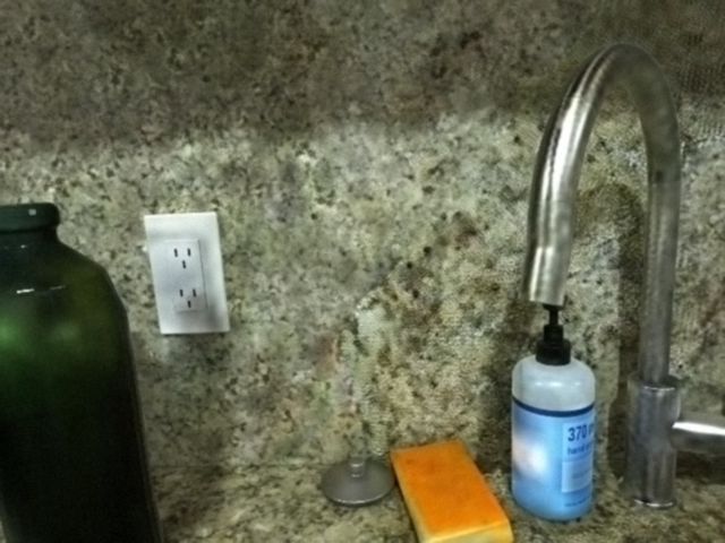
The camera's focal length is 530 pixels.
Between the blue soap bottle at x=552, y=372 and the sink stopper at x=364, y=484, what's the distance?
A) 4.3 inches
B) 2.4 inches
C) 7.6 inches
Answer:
C
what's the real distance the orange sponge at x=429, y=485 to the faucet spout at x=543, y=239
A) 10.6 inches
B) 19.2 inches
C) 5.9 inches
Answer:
A
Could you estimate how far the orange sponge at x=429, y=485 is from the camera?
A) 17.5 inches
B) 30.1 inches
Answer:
A
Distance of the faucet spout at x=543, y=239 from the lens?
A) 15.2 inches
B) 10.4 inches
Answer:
B
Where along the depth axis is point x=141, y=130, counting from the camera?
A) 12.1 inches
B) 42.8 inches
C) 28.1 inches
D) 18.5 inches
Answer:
D
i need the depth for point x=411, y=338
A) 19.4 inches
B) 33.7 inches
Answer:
A
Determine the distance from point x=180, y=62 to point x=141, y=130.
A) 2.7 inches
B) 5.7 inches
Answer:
A
